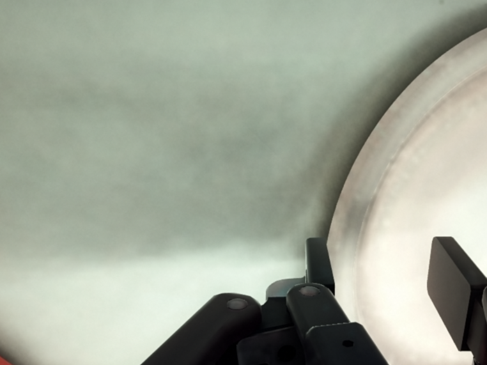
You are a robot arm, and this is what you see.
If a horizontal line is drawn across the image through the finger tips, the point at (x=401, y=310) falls below it.
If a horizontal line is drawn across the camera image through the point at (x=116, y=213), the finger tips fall below it.
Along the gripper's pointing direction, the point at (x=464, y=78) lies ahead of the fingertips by 2.0 centimetres.
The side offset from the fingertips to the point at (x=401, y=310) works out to 1.8 centimetres to the right.
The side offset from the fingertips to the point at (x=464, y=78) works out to 2.8 centimetres to the right.
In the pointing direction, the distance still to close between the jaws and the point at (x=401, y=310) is 2.8 centimetres.
